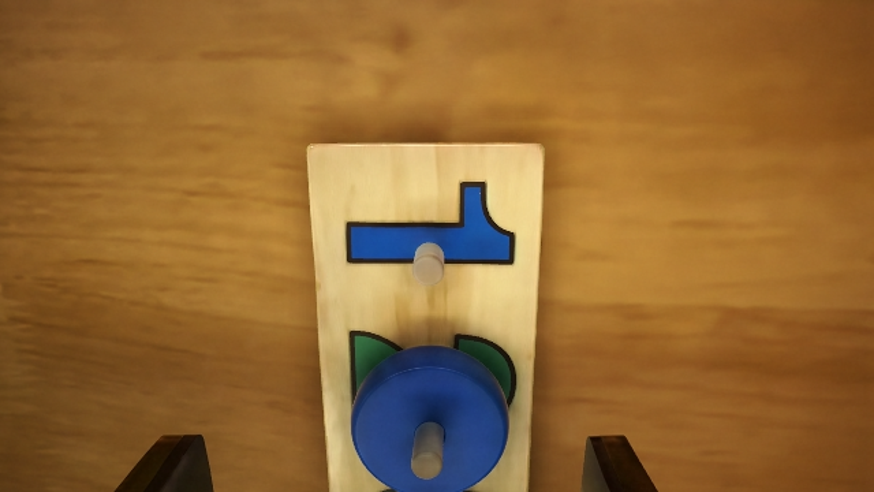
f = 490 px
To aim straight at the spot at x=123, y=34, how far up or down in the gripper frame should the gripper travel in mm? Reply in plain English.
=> Should be 84 millimetres up.
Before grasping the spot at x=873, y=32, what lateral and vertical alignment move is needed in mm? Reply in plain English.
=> 109 millimetres to the right and 85 millimetres up should do it.
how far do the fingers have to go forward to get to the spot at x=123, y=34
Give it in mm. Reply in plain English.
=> Estimated 38 millimetres.
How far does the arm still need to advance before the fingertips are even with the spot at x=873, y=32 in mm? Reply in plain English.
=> It's 38 millimetres.
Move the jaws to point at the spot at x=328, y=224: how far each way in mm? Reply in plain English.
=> Needs 17 millimetres to the left and 42 millimetres up to point at the spot at x=328, y=224.
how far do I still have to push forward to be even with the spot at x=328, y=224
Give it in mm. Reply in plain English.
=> 25 millimetres.
